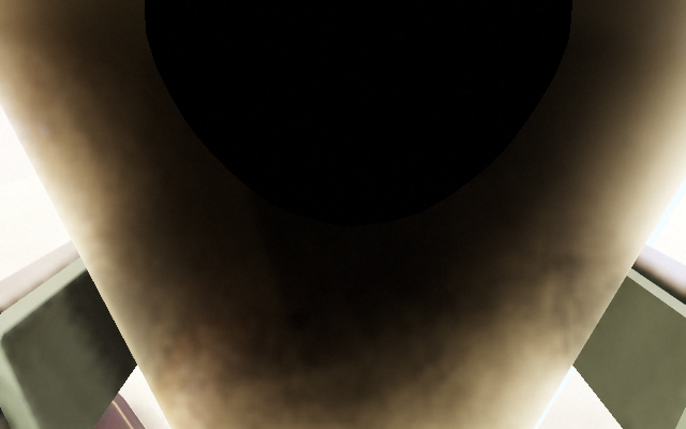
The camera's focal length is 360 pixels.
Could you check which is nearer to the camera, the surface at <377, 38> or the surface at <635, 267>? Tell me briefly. The surface at <635, 267>, by the look of it.
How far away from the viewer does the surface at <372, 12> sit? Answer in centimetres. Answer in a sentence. The camera is 7.6 centimetres from the surface at <372, 12>.
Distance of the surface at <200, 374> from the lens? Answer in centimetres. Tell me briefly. Close to 2.9 centimetres.
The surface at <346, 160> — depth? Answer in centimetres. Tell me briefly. Roughly 9.6 centimetres.
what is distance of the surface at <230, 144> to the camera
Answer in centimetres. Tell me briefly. Close to 8.1 centimetres.
